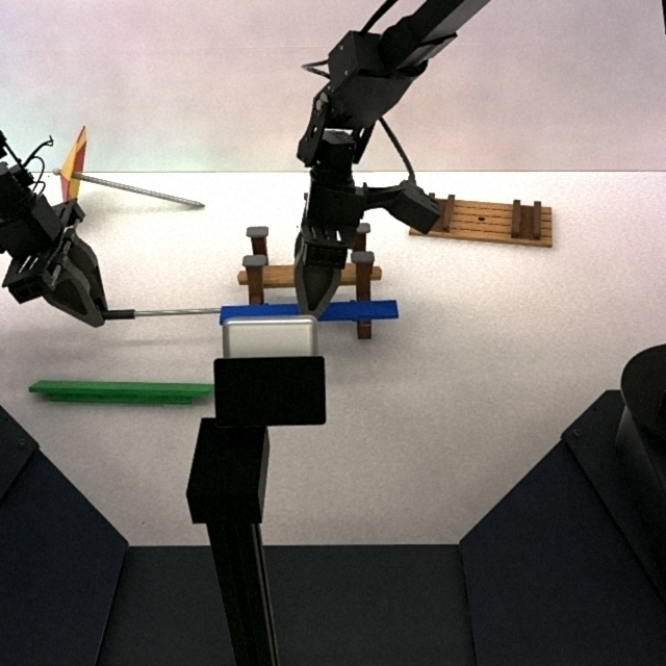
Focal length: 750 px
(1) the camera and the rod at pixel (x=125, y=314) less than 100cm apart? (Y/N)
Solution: Y
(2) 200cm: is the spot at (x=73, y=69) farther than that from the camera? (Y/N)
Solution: N
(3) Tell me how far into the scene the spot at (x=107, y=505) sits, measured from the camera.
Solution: 68.5cm
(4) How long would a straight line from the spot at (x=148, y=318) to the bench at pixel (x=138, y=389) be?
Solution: 14.5cm
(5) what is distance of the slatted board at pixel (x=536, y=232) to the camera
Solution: 99.6cm
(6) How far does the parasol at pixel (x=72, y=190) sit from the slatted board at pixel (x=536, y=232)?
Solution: 66.1cm
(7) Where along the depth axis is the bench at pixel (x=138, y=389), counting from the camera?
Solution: 77.7cm
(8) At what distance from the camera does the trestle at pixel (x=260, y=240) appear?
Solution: 88.4cm
